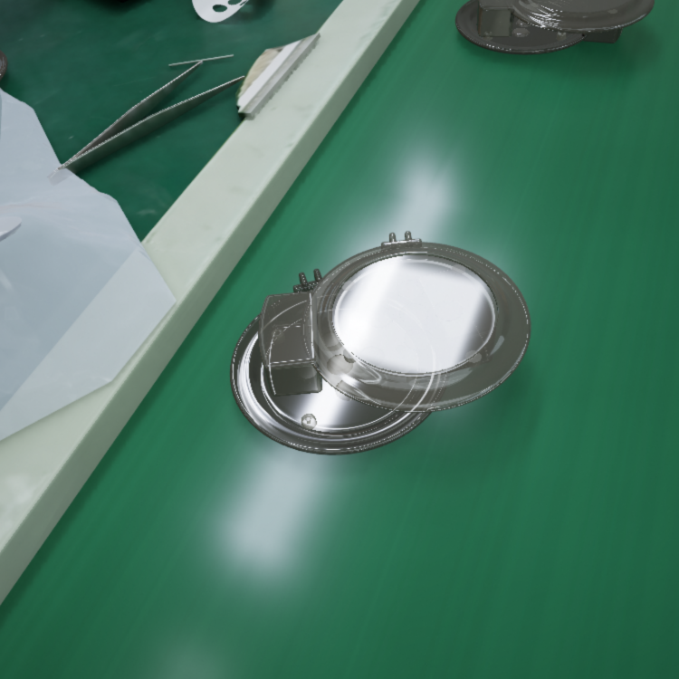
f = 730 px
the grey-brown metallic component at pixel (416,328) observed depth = 28.3 centimetres
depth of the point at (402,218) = 37.1 centimetres
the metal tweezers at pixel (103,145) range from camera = 39.9 centimetres
